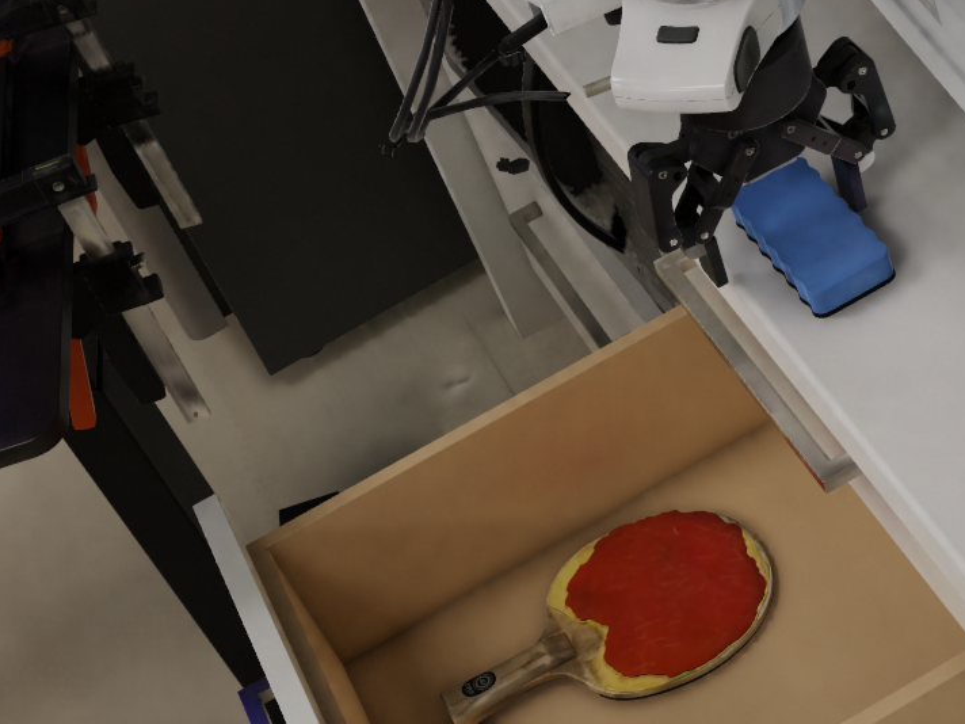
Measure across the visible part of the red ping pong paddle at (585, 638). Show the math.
Actual size ≈ 25.6 cm
Endpoints: (446, 708), (764, 549)
Size in the image = √((764 − 446)² + (708 − 549)²) = 356 px
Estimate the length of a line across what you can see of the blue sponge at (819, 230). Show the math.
Actual size ≈ 5.5 cm
Endpoints: (774, 269), (848, 207)
Size in the image = √((848 − 774)² + (269 − 207)²) = 97 px
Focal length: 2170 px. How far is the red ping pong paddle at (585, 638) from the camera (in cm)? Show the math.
Depth = focal length × actual size / size in the image = 2170 × 25.6 / 356 = 156.0 cm
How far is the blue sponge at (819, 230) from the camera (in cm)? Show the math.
Depth = focal length × actual size / size in the image = 2170 × 5.5 / 97 = 123.0 cm
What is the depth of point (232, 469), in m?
2.51
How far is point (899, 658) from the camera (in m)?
1.50
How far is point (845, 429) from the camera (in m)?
1.16
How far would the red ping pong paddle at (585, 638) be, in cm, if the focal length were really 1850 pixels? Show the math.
Depth = focal length × actual size / size in the image = 1850 × 25.6 / 356 = 133.0 cm
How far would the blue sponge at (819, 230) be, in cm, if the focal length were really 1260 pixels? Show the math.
Depth = focal length × actual size / size in the image = 1260 × 5.5 / 97 = 71.4 cm
